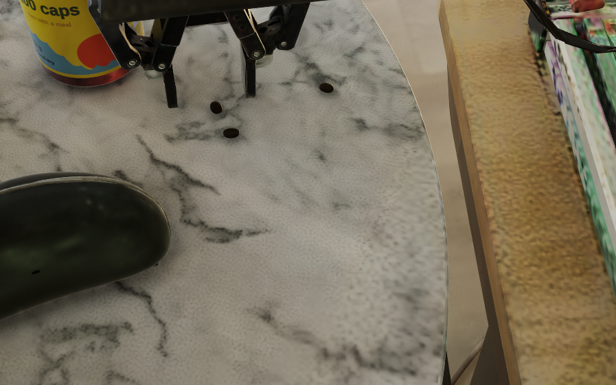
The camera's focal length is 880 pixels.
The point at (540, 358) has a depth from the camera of 534 mm.
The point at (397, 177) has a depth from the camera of 582 mm.
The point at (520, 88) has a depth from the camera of 671 mm.
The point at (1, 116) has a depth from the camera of 614 mm.
